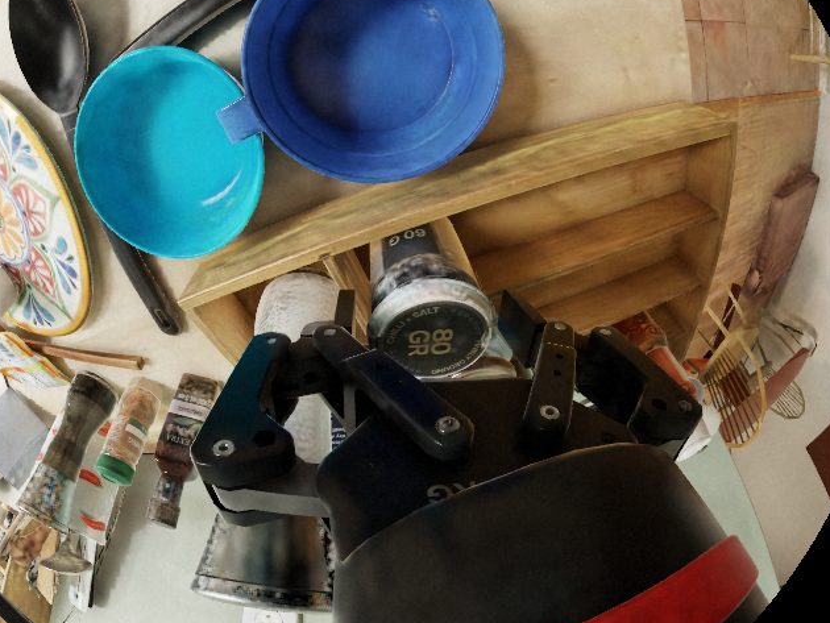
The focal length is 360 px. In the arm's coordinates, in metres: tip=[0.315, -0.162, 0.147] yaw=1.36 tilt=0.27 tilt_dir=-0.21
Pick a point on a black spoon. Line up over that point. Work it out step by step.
Black spoon: at (61, 48)
Going straight down, the gripper lands at: (413, 243)
Gap right in the image ~ -0.226 m
Gap up in the image ~ 0.148 m
Image right, in the arm's axes = (cos(yaw), sin(yaw)) = (cos(1.36), sin(1.36)) = (0.209, 0.978)
Image up, in the arm's axes = (-sin(yaw), cos(yaw)) = (-0.978, 0.209)
Move = gap right * image right + gap up * image up = -0.226 * (0.209, 0.978) + 0.148 * (-0.978, 0.209) = (-0.192, -0.190) m
Target = tip + move = (0.315, -0.162) + (-0.192, -0.190) = (0.123, -0.352) m
Length of the move = sqrt((-0.192)**2 + (-0.190)**2) = 0.270 m
Lined up before the move (within 0.02 m)? 0.270 >= 0.02, so no
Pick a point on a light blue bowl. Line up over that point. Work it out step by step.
Light blue bowl: at (164, 153)
Going straight down, the gripper lands at: (413, 243)
Gap right in the image ~ -0.153 m
Gap up in the image ~ 0.061 m
Image right, in the arm's axes = (cos(yaw), sin(yaw)) = (cos(1.36), sin(1.36)) = (0.209, 0.978)
Image up, in the arm's axes = (-sin(yaw), cos(yaw)) = (-0.978, 0.209)
Move = gap right * image right + gap up * image up = -0.153 * (0.209, 0.978) + 0.061 * (-0.978, 0.209) = (-0.092, -0.137) m
Target = tip + move = (0.315, -0.162) + (-0.092, -0.137) = (0.223, -0.299) m
Length of the move = sqrt((-0.092)**2 + (-0.137)**2) = 0.165 m
Lined up before the move (within 0.02 m)? 0.165 >= 0.02, so no
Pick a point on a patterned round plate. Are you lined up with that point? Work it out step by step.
Patterned round plate: at (29, 223)
Going straight down, the gripper lands at: (413, 243)
Gap right in the image ~ -0.315 m
Gap up in the image ~ 0.024 m
Image right, in the arm's axes = (cos(yaw), sin(yaw)) = (cos(1.36), sin(1.36)) = (0.209, 0.978)
Image up, in the arm's axes = (-sin(yaw), cos(yaw)) = (-0.978, 0.209)
Move = gap right * image right + gap up * image up = -0.315 * (0.209, 0.978) + 0.024 * (-0.978, 0.209) = (-0.089, -0.303) m
Target = tip + move = (0.315, -0.162) + (-0.089, -0.303) = (0.226, -0.465) m
Length of the move = sqrt((-0.089)**2 + (-0.303)**2) = 0.316 m
Lined up (within 0.02 m)? 0.316 >= 0.02, so no
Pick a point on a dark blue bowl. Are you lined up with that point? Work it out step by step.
Dark blue bowl: at (415, 45)
Going straight down, the gripper lands at: (413, 243)
Gap right in the image ~ -0.005 m
Gap up in the image ~ 0.115 m
Image right, in the arm's axes = (cos(yaw), sin(yaw)) = (cos(1.36), sin(1.36)) = (0.209, 0.978)
Image up, in the arm's axes = (-sin(yaw), cos(yaw)) = (-0.978, 0.209)
Move = gap right * image right + gap up * image up = -0.005 * (0.209, 0.978) + 0.115 * (-0.978, 0.209) = (-0.114, 0.019) m
Target = tip + move = (0.315, -0.162) + (-0.114, 0.019) = (0.201, -0.143) m
Length of the move = sqrt((-0.114)**2 + 0.019**2) = 0.116 m
Lined up (within 0.02 m)? 0.116 >= 0.02, so no
